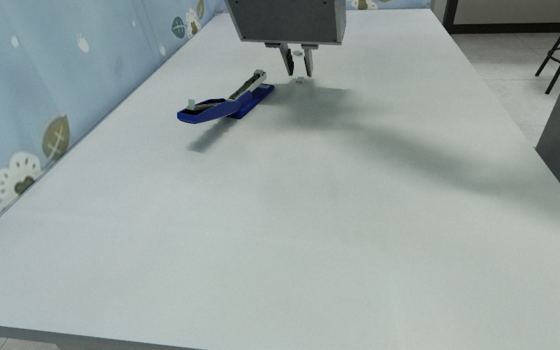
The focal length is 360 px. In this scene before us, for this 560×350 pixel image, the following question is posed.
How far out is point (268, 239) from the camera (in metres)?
0.357

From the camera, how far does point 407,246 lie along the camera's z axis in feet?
1.117

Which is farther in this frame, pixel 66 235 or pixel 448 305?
pixel 66 235

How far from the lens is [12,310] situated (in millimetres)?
309

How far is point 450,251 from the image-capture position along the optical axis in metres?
0.333

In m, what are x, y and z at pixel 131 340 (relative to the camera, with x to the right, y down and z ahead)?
(-0.116, 0.129, 0.281)

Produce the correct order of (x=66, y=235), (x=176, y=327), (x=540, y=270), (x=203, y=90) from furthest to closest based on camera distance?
1. (x=203, y=90)
2. (x=66, y=235)
3. (x=540, y=270)
4. (x=176, y=327)

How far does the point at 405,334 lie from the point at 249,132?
34.2 centimetres

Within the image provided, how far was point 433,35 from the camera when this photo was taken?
83.0cm

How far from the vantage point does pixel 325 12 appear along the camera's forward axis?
1.613 feet

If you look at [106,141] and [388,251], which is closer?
[388,251]

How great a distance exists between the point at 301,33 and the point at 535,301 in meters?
0.435

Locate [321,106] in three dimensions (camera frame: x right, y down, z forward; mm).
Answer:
(67, -109, 578)

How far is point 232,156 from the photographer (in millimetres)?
478

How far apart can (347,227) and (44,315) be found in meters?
0.281

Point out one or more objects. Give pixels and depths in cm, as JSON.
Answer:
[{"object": "blue stapler", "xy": [214, 108], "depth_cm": 49.4}]

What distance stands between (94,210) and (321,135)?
30.2 centimetres

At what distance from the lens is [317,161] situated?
45.8 centimetres
